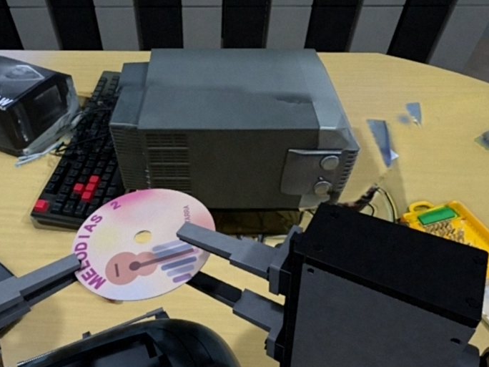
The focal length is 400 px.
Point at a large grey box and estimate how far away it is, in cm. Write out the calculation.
Position in the image: (267, 164)
Endpoints: (112, 142), (357, 142)
Apparent size = 357 - 112 = 245 px
Real size ≈ 31.7 cm
Depth = focal length · real size / apparent size = 400 · 31.7 / 245 = 51.8 cm
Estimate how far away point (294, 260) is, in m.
0.208
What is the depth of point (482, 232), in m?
0.628
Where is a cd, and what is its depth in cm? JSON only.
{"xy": [156, 214], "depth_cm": 34.8}
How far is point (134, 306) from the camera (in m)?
0.566
